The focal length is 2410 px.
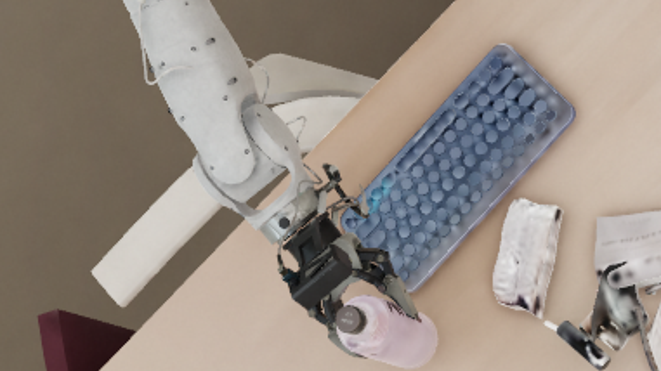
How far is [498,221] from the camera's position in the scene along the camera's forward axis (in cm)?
269.9

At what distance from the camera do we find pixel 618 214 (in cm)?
263.9

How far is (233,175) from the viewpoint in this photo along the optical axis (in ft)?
8.43

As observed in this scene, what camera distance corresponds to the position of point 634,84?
2.66m

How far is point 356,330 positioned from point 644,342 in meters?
0.32

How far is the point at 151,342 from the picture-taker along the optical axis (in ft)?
9.39

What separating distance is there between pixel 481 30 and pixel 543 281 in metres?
0.31

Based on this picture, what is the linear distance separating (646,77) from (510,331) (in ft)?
1.04

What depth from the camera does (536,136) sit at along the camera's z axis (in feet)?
8.82

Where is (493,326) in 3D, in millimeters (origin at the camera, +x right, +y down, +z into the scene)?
(180, 156, 2677)

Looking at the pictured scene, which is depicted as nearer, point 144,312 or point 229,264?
point 229,264

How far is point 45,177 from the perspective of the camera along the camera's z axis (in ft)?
12.73

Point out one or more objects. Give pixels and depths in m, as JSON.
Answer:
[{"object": "lilac bottle", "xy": [387, 345], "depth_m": 2.555}, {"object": "crinkled whitish packet", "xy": [523, 262], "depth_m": 2.645}, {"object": "blue keyboard", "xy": [469, 127], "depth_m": 2.721}]

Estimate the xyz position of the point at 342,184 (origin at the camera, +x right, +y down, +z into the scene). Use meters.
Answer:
(0.014, -0.001, 2.793)

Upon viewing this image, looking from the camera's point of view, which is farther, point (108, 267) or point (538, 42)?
point (108, 267)

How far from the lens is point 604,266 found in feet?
8.54

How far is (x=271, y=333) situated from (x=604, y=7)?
0.54 m

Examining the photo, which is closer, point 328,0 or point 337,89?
point 337,89
